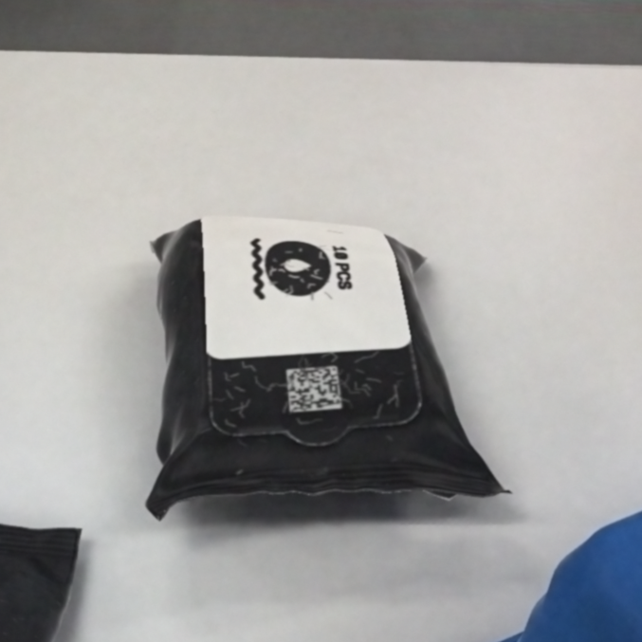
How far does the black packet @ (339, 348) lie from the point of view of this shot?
353 millimeters.
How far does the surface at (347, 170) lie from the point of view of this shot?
488 millimeters.
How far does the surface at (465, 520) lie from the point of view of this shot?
352 millimeters.
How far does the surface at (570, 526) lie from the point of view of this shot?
351 millimeters.
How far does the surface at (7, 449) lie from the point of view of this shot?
368 millimeters.
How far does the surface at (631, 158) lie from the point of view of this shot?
500 millimeters.
